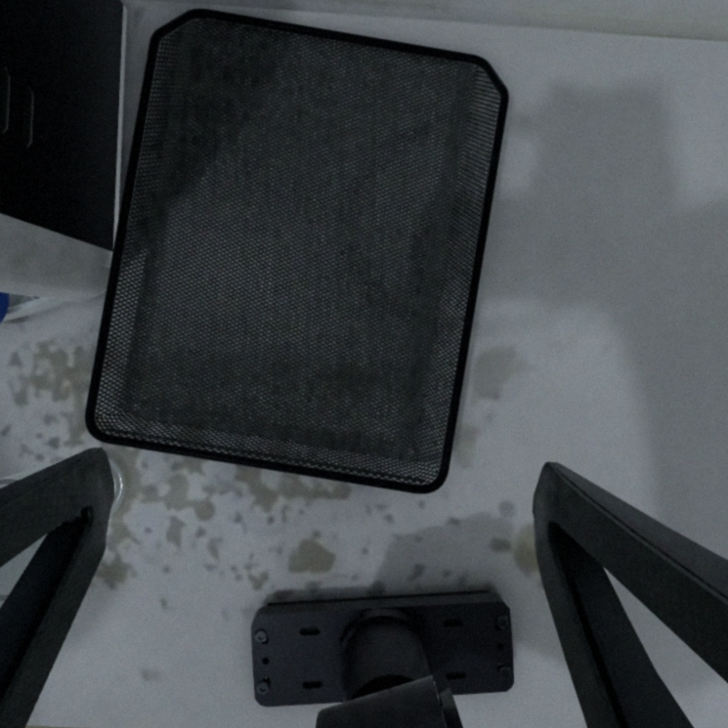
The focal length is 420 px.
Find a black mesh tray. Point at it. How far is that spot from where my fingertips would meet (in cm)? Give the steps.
Where the fingertips would meet: at (321, 481), depth ≈ 9.3 cm
Black mesh tray: at (458, 111), depth ≈ 34.0 cm
Ahead = object depth - fingertip depth = 34.0 - 9.3 = 24.7 cm
Right of the fingertips ≈ 9.8 cm
Down from the fingertips ≈ -21.0 cm
Straight-line distance = √(ahead² + right² + down²) = √(24.7² + 9.8² + (-21.0)²) = 33.9 cm
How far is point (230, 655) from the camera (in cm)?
33.9
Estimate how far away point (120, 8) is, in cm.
33.1
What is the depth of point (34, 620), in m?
0.07
